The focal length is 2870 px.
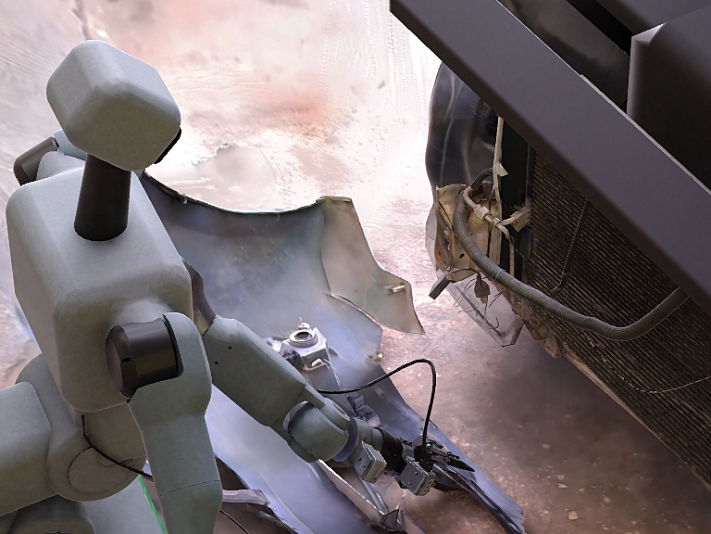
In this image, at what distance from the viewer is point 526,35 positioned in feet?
14.486

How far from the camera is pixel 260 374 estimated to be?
448.2 centimetres

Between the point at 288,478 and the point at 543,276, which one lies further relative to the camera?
the point at 288,478

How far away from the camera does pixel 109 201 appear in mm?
3929

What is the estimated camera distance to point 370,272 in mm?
4956

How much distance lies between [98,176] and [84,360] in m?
0.253

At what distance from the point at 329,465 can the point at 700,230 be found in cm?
92.3

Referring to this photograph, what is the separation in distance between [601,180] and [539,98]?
0.674 feet

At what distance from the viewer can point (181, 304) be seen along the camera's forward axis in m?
3.946

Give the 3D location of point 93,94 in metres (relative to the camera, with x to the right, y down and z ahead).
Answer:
(-0.345, -0.227, 3.780)

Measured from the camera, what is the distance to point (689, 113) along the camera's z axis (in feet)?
14.287

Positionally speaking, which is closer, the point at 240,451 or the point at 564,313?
the point at 564,313

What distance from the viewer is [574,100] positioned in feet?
14.097

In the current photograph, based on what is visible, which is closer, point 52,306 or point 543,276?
point 52,306

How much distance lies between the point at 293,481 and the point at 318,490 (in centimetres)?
4.4

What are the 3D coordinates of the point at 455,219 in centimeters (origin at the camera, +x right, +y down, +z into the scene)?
(15.3, -7.3, 442.1)

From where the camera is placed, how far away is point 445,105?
15.794ft
